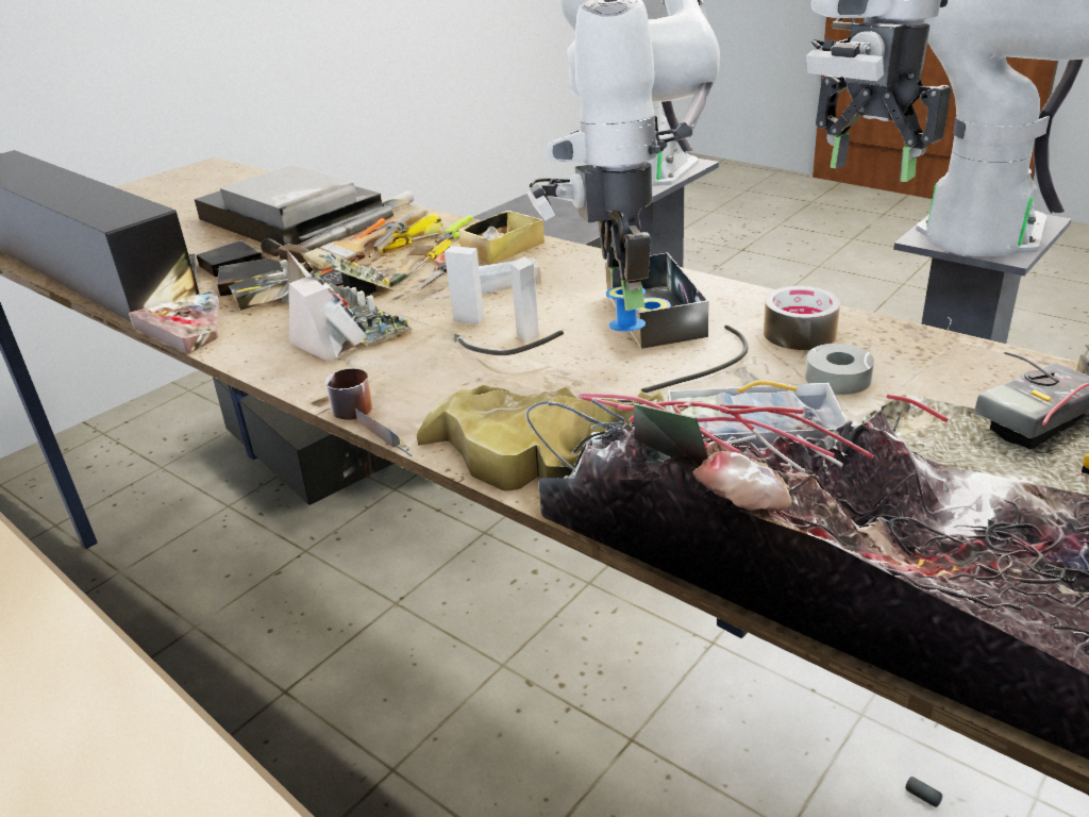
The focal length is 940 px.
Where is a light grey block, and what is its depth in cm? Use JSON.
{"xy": [466, 280], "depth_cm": 134.6}
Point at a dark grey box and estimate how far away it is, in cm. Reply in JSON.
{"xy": [109, 237], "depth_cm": 138.1}
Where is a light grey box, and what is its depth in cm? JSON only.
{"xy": [288, 190], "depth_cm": 171.6}
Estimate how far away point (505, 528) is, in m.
2.222
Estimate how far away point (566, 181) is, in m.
1.174
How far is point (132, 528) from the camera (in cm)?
231.8
